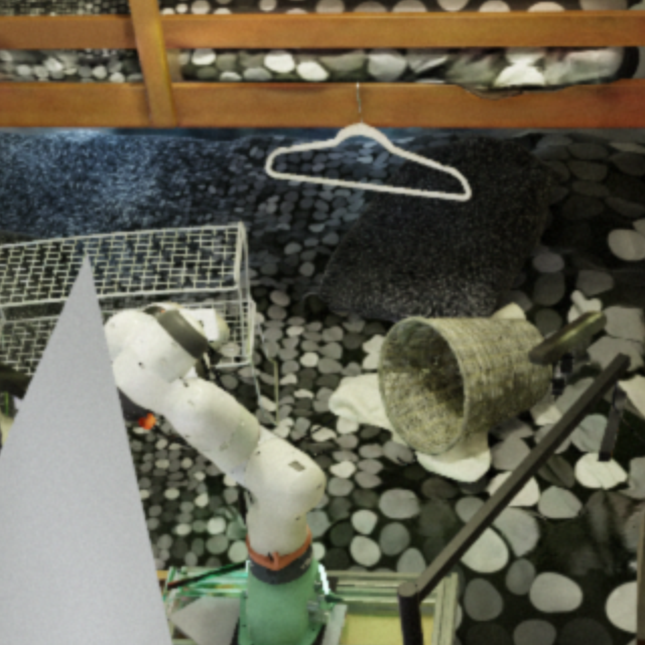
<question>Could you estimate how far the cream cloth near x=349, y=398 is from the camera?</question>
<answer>4.60 meters</answer>
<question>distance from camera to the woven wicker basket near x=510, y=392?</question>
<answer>4.40 meters</answer>
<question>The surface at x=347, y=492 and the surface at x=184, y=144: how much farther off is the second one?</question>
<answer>1.17 meters</answer>
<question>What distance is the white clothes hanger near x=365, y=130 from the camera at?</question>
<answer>4.29 meters</answer>
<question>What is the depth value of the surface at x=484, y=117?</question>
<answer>4.24 meters</answer>
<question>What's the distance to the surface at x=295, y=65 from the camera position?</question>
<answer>4.25 meters</answer>
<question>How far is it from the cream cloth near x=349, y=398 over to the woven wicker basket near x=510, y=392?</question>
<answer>0.38 meters</answer>
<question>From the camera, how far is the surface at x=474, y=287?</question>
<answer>4.74 meters</answer>
